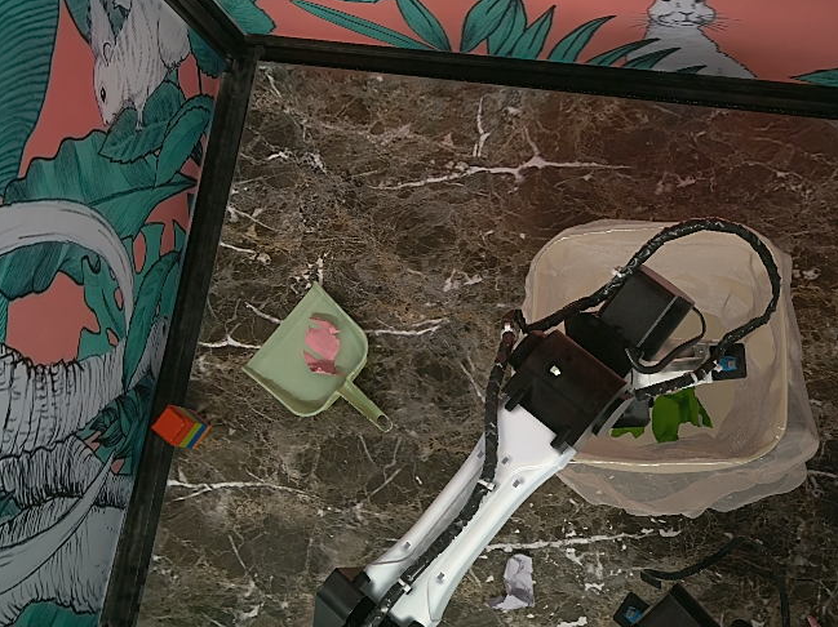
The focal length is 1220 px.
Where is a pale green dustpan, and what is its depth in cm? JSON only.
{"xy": [287, 373], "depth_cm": 137.0}
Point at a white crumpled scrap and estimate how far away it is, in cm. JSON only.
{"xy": [521, 587], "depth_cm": 125.3}
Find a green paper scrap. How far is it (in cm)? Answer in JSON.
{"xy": [669, 409], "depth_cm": 121.2}
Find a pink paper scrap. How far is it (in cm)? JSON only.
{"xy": [326, 339], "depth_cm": 136.5}
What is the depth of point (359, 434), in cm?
133.6
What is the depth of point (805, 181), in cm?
127.0
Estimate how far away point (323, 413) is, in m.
1.351
